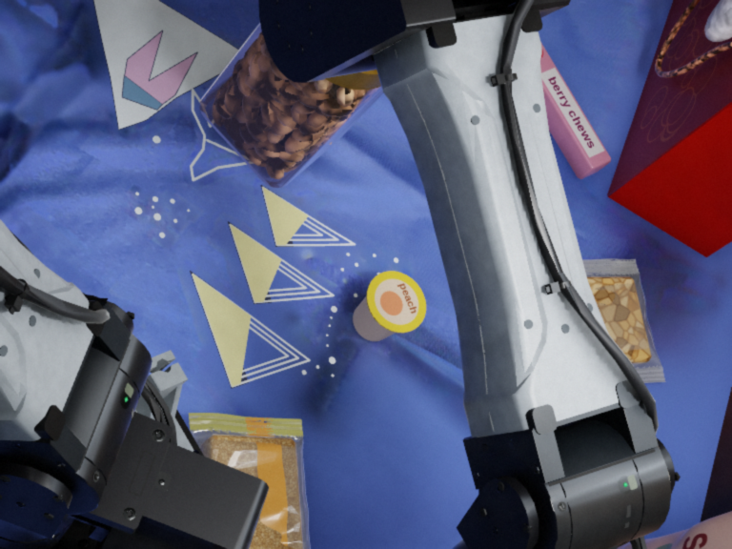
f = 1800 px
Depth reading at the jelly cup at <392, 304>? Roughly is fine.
109 cm
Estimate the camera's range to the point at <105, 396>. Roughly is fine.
72 cm
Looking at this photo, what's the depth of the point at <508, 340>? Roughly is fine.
78 cm
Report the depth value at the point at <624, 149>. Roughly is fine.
126 cm
